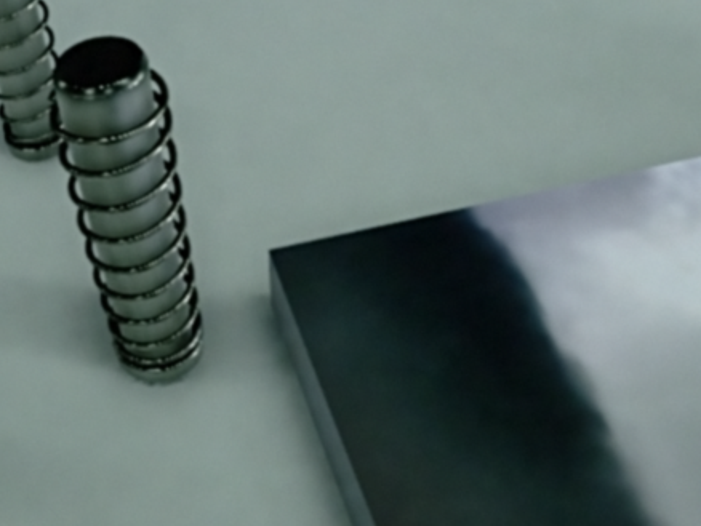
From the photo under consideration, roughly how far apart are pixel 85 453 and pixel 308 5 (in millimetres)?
134

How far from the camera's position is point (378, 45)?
19.7 cm

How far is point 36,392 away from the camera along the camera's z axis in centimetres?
13.0

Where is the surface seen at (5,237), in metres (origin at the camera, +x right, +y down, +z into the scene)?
(-0.069, -0.005, 0.151)

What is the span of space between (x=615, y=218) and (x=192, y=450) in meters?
0.08

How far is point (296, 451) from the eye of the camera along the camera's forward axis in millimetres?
126

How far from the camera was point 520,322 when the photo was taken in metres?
0.12

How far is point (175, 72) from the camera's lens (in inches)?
7.35

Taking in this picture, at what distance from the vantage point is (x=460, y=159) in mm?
172

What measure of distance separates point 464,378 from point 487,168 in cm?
6.6

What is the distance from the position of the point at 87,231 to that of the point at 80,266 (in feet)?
0.14

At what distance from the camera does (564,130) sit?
0.18m

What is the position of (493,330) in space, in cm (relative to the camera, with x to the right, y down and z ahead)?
(2.2, 1.0, 12.3)

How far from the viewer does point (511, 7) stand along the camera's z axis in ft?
0.70

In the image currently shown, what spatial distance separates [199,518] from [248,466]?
0.46 inches

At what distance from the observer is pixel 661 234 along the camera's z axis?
0.451 ft

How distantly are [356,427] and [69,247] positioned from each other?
72 mm

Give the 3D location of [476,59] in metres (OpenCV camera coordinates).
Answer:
(0.031, -0.050, 0.196)
